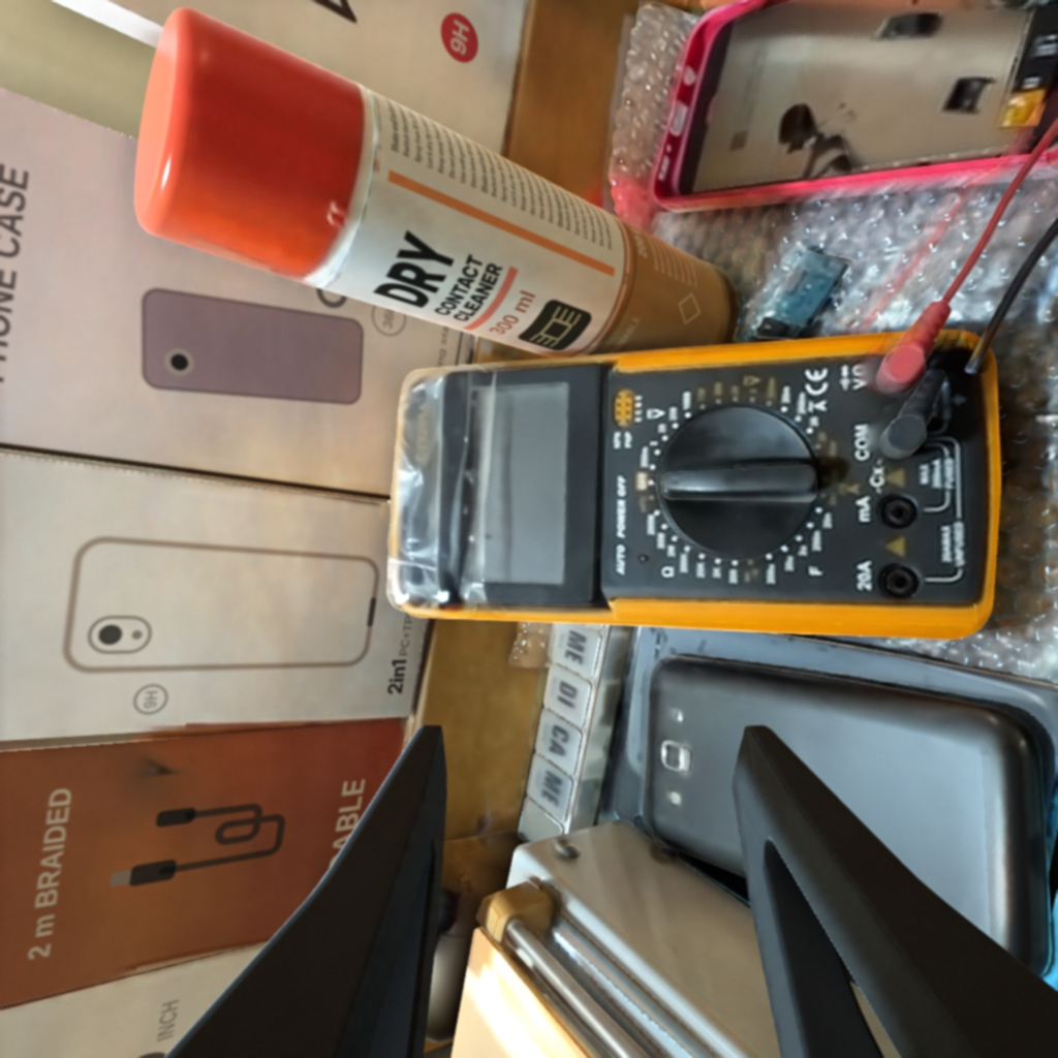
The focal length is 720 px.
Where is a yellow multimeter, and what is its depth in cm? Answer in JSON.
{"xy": [638, 515], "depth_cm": 22.1}
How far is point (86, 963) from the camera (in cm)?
25.7
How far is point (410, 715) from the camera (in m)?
0.315
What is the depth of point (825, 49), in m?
0.255
